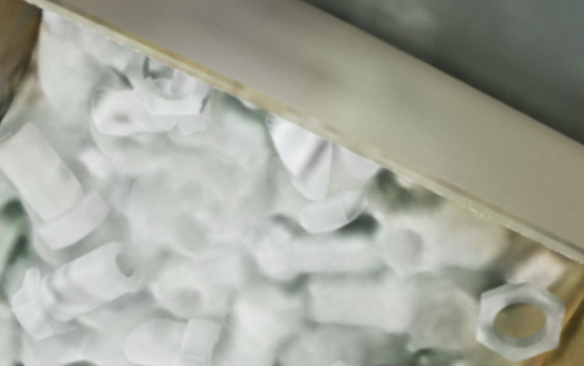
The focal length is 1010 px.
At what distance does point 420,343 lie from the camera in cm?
21.7

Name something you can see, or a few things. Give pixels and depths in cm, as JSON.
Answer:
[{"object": "fastener box", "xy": [521, 189], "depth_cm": 18.4}]

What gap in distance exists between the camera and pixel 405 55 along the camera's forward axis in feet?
0.686

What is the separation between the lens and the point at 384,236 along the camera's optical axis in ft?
0.676

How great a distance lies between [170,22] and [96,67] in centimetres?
3.7

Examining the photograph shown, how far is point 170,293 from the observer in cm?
21.9

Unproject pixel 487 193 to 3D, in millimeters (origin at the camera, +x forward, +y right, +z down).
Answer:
(178, 35, 2)

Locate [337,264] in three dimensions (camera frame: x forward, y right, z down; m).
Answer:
(0.209, 0.009, 0.017)

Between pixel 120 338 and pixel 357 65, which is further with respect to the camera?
pixel 120 338

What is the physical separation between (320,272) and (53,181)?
59 mm

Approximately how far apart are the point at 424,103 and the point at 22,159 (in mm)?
83

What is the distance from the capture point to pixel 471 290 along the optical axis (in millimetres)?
208

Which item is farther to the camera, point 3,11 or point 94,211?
point 94,211

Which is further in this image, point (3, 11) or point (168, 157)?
point (168, 157)

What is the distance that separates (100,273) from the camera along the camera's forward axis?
0.209 m

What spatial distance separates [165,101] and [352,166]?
0.039 meters

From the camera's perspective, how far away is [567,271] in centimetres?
20.5

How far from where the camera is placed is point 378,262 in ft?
0.700
